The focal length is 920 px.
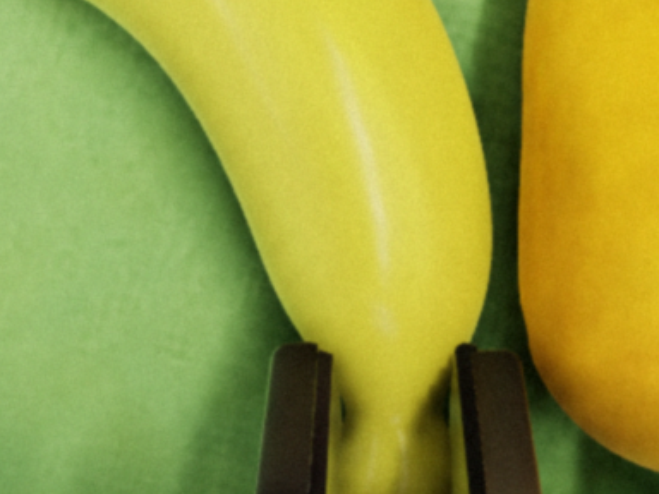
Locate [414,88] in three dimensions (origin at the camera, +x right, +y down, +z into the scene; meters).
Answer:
(0.009, -0.016, 0.092)

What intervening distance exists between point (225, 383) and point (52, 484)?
26 millimetres

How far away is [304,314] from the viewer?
0.098m

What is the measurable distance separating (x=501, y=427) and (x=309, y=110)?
0.036m

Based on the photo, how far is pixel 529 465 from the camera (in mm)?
87

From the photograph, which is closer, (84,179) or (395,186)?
(395,186)

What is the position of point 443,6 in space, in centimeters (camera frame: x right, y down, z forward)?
(1.5, -3.1, 11.7)

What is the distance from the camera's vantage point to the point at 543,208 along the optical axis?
9.4cm

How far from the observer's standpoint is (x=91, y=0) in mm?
105

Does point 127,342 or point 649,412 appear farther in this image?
point 127,342

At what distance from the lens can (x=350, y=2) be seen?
0.091m

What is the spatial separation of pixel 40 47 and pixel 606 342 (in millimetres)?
79

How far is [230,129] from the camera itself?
0.095 metres

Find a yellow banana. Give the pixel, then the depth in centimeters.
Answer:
(338, 40), 9.0 centimeters

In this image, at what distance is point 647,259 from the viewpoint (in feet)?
0.273

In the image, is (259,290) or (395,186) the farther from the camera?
(259,290)

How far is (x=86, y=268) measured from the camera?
4.83 inches

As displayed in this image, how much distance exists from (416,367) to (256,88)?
0.034 meters
